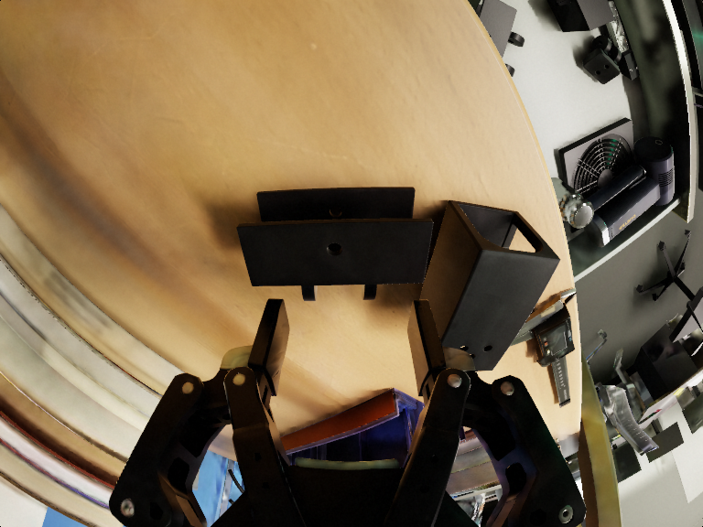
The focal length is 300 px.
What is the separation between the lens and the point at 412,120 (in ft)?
0.399

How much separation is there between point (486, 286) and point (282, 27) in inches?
5.47

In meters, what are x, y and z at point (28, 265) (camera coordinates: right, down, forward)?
(-0.247, 0.002, 0.136)

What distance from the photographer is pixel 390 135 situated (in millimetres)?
126

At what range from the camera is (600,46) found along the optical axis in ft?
0.579

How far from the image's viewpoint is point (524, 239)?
0.521ft

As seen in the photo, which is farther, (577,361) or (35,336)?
(577,361)

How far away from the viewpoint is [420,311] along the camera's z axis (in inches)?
4.78

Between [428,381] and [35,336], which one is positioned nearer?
[428,381]

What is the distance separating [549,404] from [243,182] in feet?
1.382

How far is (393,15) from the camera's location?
94 millimetres

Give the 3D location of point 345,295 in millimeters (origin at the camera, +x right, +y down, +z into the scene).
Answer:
(-4, 19, 180)

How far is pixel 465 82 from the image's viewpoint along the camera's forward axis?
0.110m

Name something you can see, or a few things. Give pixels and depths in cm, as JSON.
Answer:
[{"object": "black bracket", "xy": [380, 252], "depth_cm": 11.9}, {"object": "caliper", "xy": [558, 318], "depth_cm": 18.6}]

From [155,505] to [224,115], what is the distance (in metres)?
0.150

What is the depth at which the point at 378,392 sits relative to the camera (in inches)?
9.80

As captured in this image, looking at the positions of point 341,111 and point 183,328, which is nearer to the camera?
point 341,111

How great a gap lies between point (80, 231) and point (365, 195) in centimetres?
19.1
